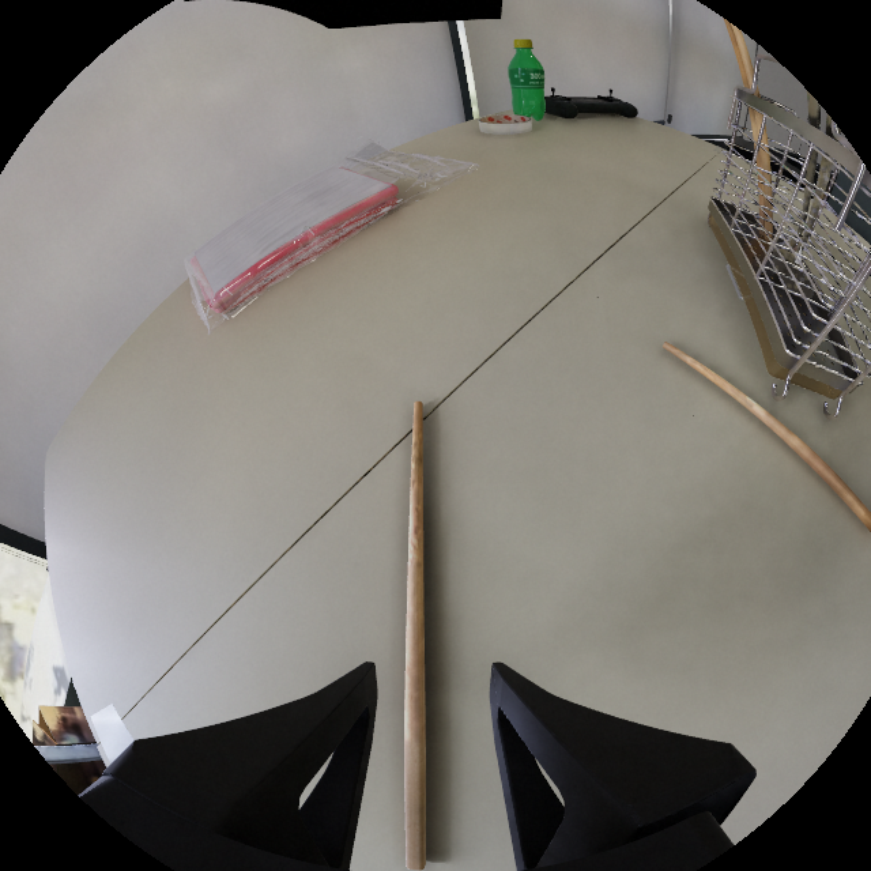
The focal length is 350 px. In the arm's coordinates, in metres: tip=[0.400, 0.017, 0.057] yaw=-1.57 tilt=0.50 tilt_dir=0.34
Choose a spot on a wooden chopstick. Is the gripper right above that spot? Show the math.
Wooden chopstick: at (414, 711)
Spot straight below the gripper: (452, 658)
Error right in the picture ≈ -0.014 m
Error up in the picture ≈ -0.023 m
Picture right, in the arm's axes = (cos(yaw), sin(yaw)) = (cos(-1.57), sin(-1.57)) = (0.001, -1.000)
Picture up, in the arm's axes = (-sin(yaw), cos(yaw)) = (1.000, 0.001)
Move = error right * picture right + error up * picture up = -0.014 * (0.001, -1.000) + (-0.023) * (1.000, 0.001) = (-0.023, 0.014) m
Target = tip + move = (0.400, 0.017) + (-0.023, 0.014) = (0.377, 0.031) m
Distance to move = sqrt((-0.023)^2 + 0.014^2) = 0.027 m
Lined up (within 0.02 m)? 0.027 >= 0.02, so no
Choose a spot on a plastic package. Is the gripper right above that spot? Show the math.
Plastic package: at (276, 221)
Spot straight below the gripper: (452, 658)
Error right in the picture ≈ -0.168 m
Error up in the picture ≈ 0.351 m
Picture right, in the arm's axes = (cos(yaw), sin(yaw)) = (cos(-1.57), sin(-1.57)) = (0.001, -1.000)
Picture up, in the arm's axes = (-sin(yaw), cos(yaw)) = (1.000, 0.001)
Move = error right * picture right + error up * picture up = -0.168 * (0.001, -1.000) + 0.351 * (1.000, 0.001) = (0.351, 0.168) m
Target = tip + move = (0.400, 0.017) + (0.351, 0.168) = (0.751, 0.185) m
Distance to move = sqrt(0.351^2 + 0.168^2) = 0.389 m
Lined up (within 0.02 m)? 0.389 >= 0.02, so no
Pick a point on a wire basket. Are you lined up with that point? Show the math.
Wire basket: at (818, 342)
Spot straight below the gripper: (452, 658)
Error right in the picture ≈ 0.203 m
Error up in the picture ≈ 0.113 m
Picture right, in the arm's axes = (cos(yaw), sin(yaw)) = (cos(-1.57), sin(-1.57)) = (0.001, -1.000)
Picture up, in the arm's axes = (-sin(yaw), cos(yaw)) = (1.000, 0.001)
Move = error right * picture right + error up * picture up = 0.203 * (0.001, -1.000) + 0.113 * (1.000, 0.001) = (0.113, -0.203) m
Target = tip + move = (0.400, 0.017) + (0.113, -0.203) = (0.513, -0.186) m
Distance to move = sqrt(0.113^2 + (-0.203)^2) = 0.232 m
Lined up (within 0.02 m)? 0.232 >= 0.02, so no
